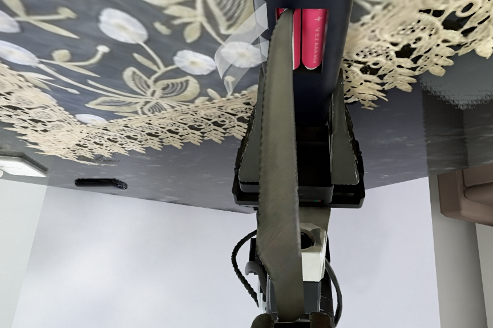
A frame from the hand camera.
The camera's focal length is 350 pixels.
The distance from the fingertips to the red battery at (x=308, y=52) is 0.124 meters.
